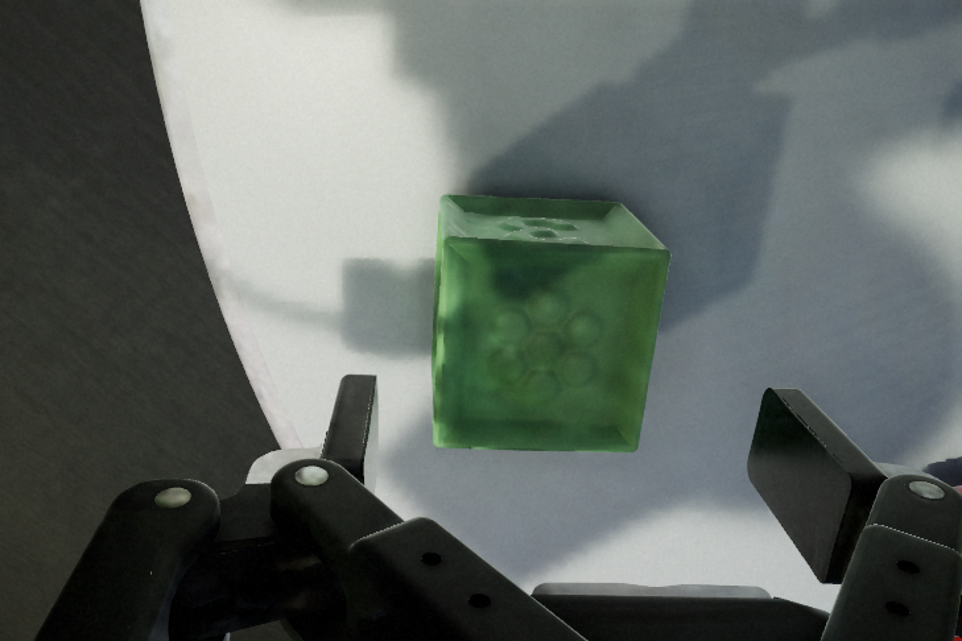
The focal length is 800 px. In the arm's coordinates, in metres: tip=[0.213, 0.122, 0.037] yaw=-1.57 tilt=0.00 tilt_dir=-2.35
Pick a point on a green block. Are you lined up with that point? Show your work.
Green block: pixel (544, 315)
Where the gripper would land: (543, 354)
Error right in the image ≈ -0.001 m
Error up in the image ≈ 0.010 m
Image right, in the arm's axes = (cos(yaw), sin(yaw)) = (cos(-1.57), sin(-1.57)) = (0.001, -1.000)
Image up, in the arm's axes = (-sin(yaw), cos(yaw)) = (1.000, 0.001)
Move = error right · image right + error up · image up = -0.001 · (0.001, -1.000) + 0.010 · (1.000, 0.001) = (0.010, 0.001) m
Goal = tip + move = (0.213, 0.122) + (0.010, 0.001) = (0.223, 0.123) m
Distance to move = √(0.010² + 0.001²) = 0.010 m
Lined up (within 0.02 m)? 0.010 < 0.02, so yes
